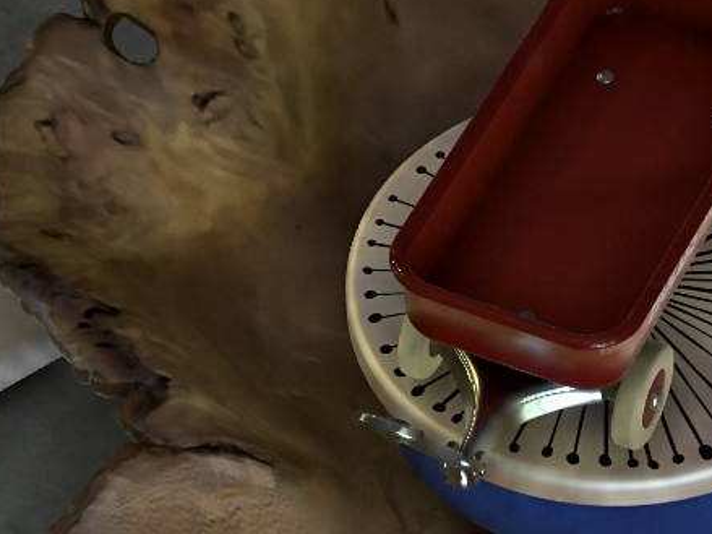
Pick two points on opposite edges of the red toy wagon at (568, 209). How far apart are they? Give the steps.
Actual size ≈ 5.0 cm
Edge pixels: (454, 144), (683, 275)
Size in pixels = sqrt((683 - 454)^2 + (275 - 144)^2) = 264 px
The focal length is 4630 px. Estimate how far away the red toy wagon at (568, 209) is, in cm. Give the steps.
Distance = focal length * actual size / size in pixels = 4630 * 5.0 / 264 = 87.7 cm
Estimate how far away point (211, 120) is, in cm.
94.5
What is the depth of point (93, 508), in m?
0.86
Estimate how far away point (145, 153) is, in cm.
93.7
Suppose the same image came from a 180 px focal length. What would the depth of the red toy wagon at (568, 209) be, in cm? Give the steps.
Distance = focal length * actual size / size in pixels = 180 * 5.0 / 264 = 3.4 cm
